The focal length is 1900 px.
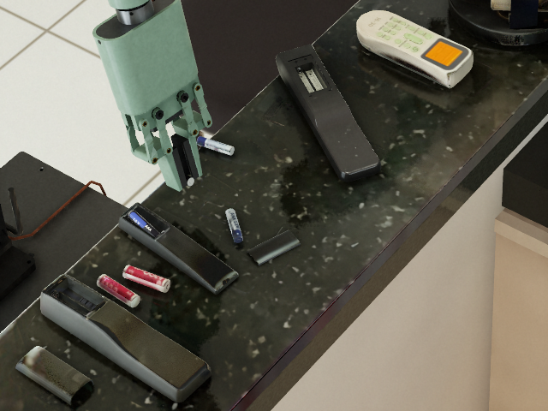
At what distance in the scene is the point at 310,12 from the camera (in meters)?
2.906

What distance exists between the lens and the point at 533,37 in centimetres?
219.7

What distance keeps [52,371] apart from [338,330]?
0.307 metres

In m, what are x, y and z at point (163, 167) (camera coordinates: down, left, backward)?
(-0.040, 0.116, -2.000)

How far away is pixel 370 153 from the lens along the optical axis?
2.087 metres

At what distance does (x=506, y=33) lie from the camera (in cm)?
219.5

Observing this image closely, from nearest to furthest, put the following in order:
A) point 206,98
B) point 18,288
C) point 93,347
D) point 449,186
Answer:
point 93,347 → point 449,186 → point 206,98 → point 18,288

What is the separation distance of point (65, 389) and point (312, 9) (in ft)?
3.816

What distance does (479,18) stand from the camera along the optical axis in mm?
2215

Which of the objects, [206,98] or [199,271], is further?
[206,98]

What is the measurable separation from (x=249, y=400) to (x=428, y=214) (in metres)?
0.315

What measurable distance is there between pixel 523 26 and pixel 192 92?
1.459ft

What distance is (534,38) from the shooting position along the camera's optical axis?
2.200 metres

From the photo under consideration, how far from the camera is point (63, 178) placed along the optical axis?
3170 mm

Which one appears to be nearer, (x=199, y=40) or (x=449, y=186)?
(x=449, y=186)

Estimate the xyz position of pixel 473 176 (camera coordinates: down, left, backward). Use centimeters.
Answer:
(-3.2, -22.3, -212.1)

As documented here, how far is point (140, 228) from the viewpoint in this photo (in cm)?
202.6
